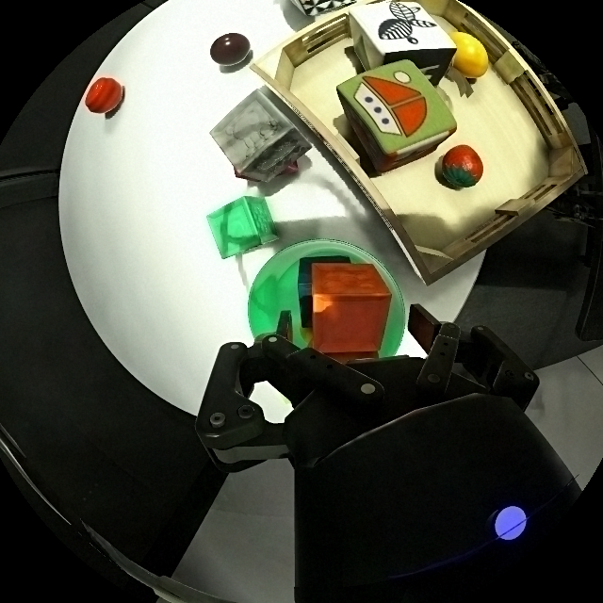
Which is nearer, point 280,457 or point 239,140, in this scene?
point 280,457

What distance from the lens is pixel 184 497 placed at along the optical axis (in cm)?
75.6

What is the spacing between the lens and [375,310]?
162 mm

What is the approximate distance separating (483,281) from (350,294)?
3.514 feet

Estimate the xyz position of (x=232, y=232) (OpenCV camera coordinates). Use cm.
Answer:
(-7.4, -7.4, 23.6)

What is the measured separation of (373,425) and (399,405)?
0.013 meters

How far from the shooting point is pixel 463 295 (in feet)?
0.801

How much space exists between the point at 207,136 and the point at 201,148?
0.020 metres

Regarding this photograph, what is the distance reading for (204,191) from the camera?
0.912 feet

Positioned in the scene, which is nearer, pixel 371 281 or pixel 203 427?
pixel 203 427

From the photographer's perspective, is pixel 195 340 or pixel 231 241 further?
pixel 195 340

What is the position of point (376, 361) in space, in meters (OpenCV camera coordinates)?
(0.033, 0.026, 0.097)

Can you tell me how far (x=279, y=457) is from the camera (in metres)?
0.069

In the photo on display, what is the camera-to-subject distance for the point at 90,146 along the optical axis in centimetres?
29.1

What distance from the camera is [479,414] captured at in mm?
33

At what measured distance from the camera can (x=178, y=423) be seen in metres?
0.884

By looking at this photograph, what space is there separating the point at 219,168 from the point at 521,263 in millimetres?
1257
